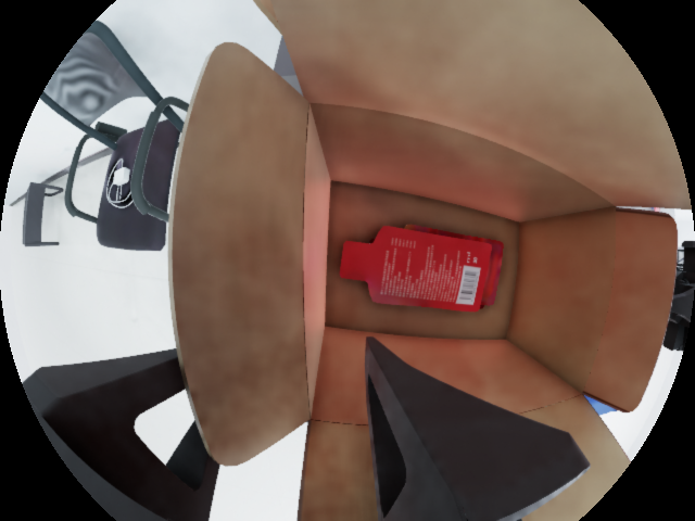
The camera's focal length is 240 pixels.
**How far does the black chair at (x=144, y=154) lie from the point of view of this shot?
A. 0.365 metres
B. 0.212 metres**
A. 0.365 metres

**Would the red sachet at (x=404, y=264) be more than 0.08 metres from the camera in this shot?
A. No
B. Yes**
B. Yes

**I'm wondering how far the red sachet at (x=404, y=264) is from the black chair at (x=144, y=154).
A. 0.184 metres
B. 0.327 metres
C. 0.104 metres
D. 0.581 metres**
D. 0.581 metres

